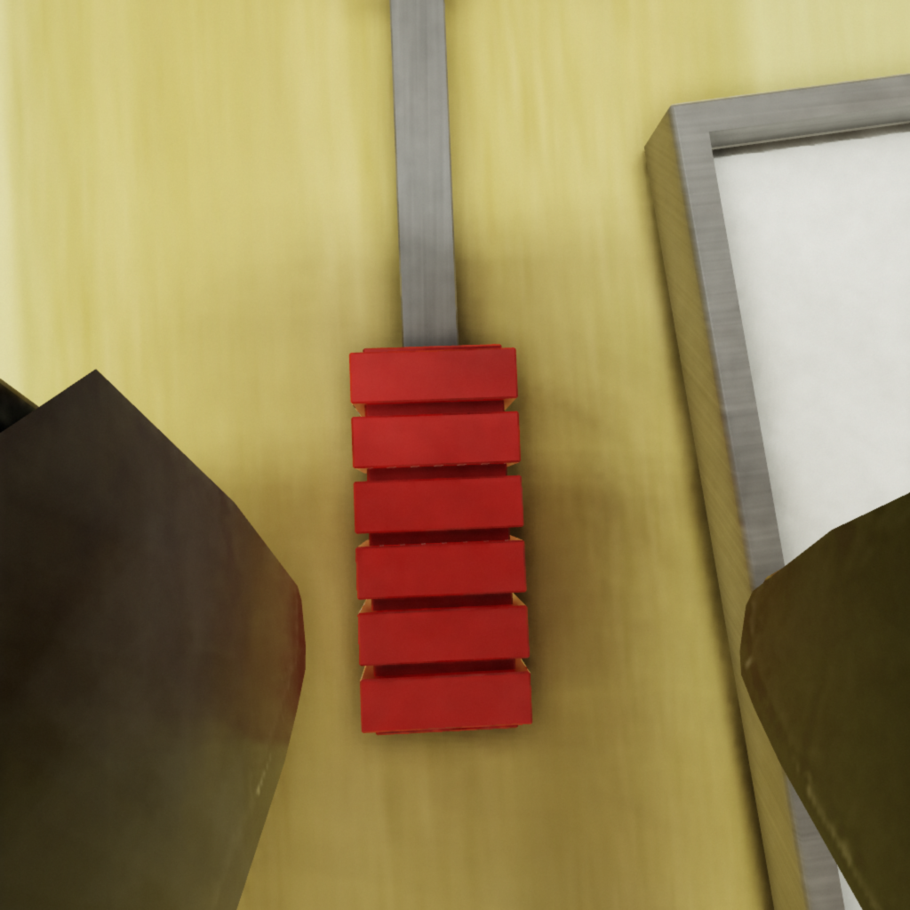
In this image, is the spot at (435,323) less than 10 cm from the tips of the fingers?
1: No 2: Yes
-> 2
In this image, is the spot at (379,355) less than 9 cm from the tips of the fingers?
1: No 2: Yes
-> 2
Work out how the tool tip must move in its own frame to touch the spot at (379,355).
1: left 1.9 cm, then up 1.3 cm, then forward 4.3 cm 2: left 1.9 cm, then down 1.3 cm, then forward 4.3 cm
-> 1
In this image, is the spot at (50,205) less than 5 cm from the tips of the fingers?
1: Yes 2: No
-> 2
